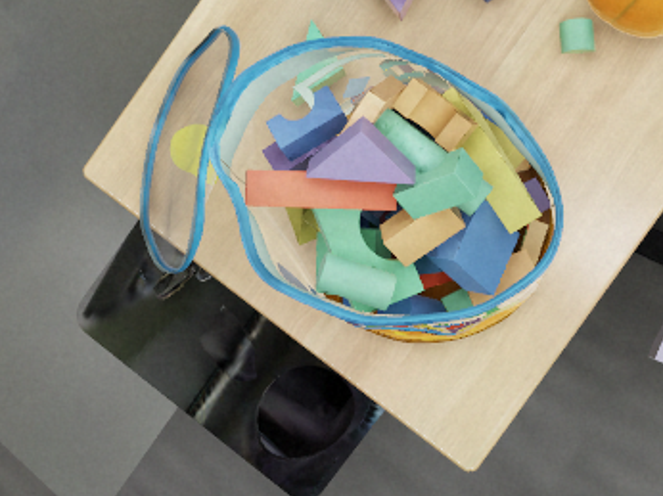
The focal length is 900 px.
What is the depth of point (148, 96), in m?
1.16
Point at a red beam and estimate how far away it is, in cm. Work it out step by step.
Pixel: (378, 196)
Opposite edges: (245, 187), (392, 192)
Size in pixels = √((392 - 245)² + (192 - 187)²) = 147 px
True size ≈ 14.5 cm
Distance = focal length · true size / size in pixels = 900 · 14.5 / 147 = 88.8 cm
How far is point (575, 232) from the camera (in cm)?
100.6
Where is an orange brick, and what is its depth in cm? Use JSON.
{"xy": [418, 232], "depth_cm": 88.9}
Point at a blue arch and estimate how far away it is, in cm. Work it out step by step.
Pixel: (311, 127)
Opposite edges: (275, 143), (339, 105)
Size in pixels = √((339 - 275)² + (143 - 105)²) = 74 px
True size ≈ 7.5 cm
Distance = focal length · true size / size in pixels = 900 · 7.5 / 74 = 91.2 cm
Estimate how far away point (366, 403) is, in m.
1.52
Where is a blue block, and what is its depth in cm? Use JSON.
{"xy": [457, 257], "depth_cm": 88.4}
